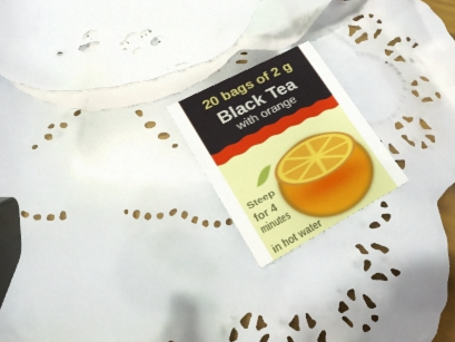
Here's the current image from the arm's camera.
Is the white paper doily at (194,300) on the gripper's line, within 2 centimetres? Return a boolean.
False
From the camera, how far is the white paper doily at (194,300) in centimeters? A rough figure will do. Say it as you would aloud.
Nineteen centimetres.
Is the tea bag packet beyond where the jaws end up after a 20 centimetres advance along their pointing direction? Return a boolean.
False
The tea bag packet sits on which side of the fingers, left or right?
Right.
